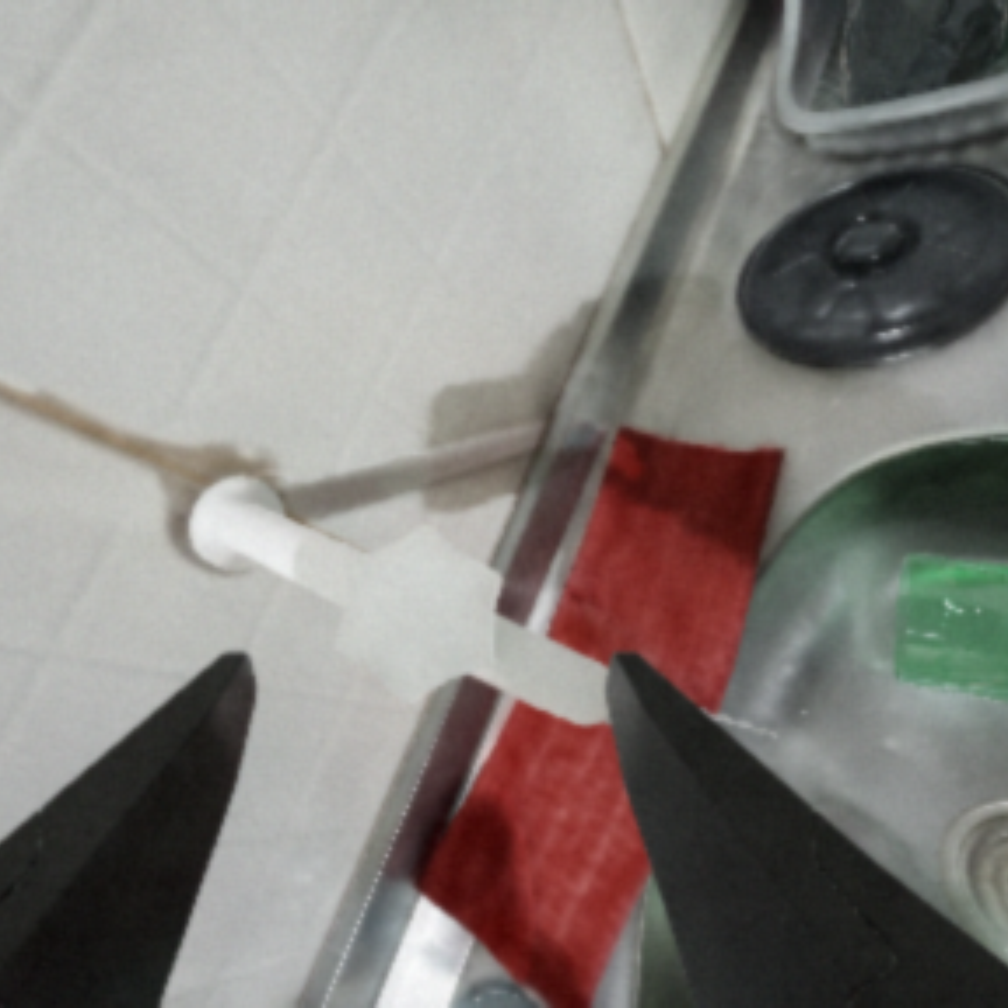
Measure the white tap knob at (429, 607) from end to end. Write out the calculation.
Real size ≈ 3.0 cm
Endpoints: (336, 650), (500, 575)
Size in the image = √((500 − 336)² + (650 − 575)²) = 180 px
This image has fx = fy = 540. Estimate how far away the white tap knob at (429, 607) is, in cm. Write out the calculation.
Depth = focal length × real size ÷ size in the image = 540 × 3.0 ÷ 180 = 9.0 cm
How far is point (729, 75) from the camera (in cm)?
40.5
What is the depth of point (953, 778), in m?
0.322
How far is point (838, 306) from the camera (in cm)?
32.0
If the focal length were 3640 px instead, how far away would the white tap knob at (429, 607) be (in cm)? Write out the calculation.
Depth = focal length × real size ÷ size in the image = 3640 × 3.0 ÷ 180 = 60.7 cm
